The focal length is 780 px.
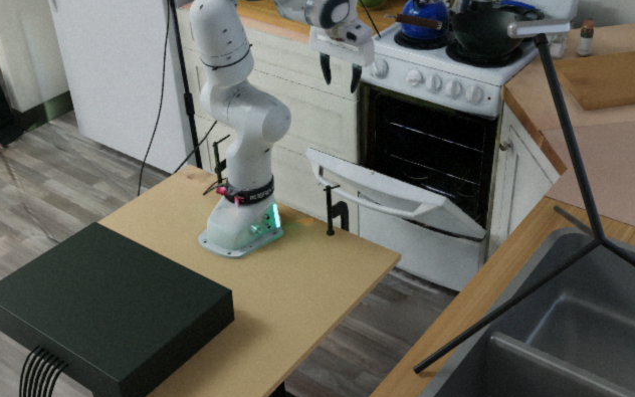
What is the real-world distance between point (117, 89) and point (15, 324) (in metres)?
1.930

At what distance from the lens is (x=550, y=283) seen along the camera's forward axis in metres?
1.758

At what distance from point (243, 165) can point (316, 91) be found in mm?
953

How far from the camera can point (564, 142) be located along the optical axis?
2.038 m

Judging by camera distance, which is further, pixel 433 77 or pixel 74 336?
pixel 433 77

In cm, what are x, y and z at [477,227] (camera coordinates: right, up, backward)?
(52.2, -9.5, -253.7)

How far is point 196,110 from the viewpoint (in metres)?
3.231

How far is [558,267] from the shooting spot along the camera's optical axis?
1386mm

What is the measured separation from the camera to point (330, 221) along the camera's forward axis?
1.953m

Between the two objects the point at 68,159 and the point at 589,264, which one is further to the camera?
the point at 68,159

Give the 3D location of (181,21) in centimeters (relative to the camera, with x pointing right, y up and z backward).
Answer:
(-52.6, 68.4, -301.7)

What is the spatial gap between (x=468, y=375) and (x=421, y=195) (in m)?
0.862

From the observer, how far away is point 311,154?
2480 millimetres

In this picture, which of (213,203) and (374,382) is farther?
(374,382)

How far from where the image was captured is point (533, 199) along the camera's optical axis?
2.216 m

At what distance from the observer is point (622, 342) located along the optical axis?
1.689m

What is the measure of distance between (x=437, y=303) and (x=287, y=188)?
0.752m
